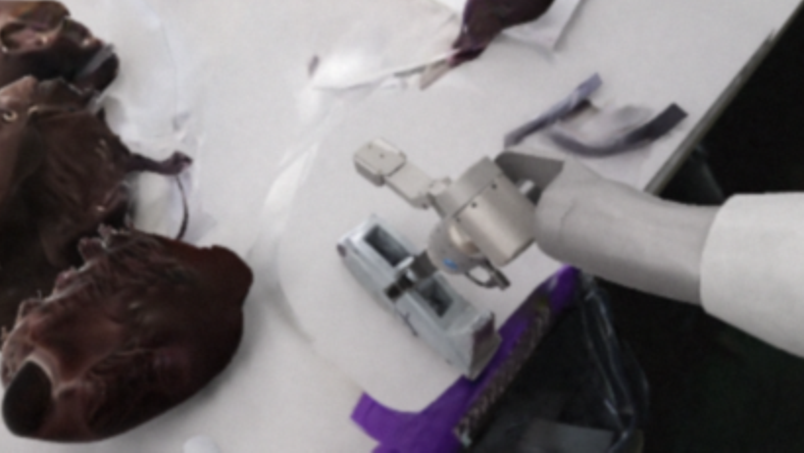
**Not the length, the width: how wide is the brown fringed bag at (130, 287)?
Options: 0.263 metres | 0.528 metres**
0.263 metres

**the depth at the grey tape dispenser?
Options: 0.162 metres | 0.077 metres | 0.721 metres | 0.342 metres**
0.721 metres

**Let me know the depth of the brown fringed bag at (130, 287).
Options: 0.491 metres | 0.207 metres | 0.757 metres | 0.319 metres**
0.757 metres

